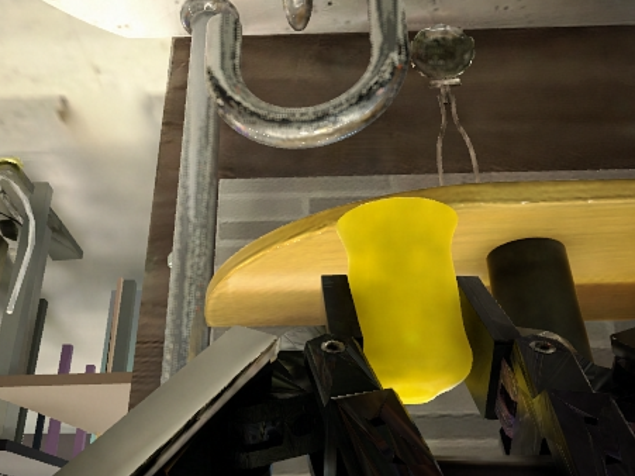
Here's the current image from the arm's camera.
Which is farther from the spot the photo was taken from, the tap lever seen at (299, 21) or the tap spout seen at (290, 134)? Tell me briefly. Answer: The tap lever, by depth.
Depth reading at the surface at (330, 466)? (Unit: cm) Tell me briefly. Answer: Looks like 10.3 centimetres.
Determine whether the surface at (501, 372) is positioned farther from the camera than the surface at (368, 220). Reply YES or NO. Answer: NO
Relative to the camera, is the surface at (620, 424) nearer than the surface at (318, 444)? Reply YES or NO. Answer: YES
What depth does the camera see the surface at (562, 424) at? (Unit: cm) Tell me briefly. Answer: Depth: 9.5 centimetres.
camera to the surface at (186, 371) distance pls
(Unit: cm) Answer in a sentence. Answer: Its depth is about 10.6 centimetres.
